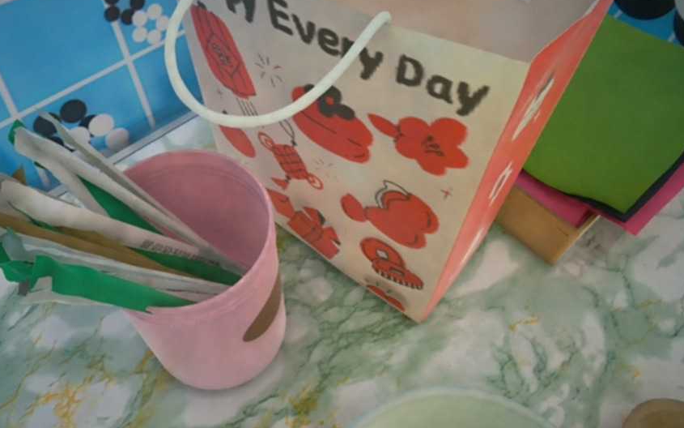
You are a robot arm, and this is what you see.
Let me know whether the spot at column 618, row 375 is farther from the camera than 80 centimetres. No.
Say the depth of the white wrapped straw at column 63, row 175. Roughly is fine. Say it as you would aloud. Twenty-five centimetres.
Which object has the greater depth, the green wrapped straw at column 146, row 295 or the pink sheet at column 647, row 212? The pink sheet.
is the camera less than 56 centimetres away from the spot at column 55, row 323 Yes.
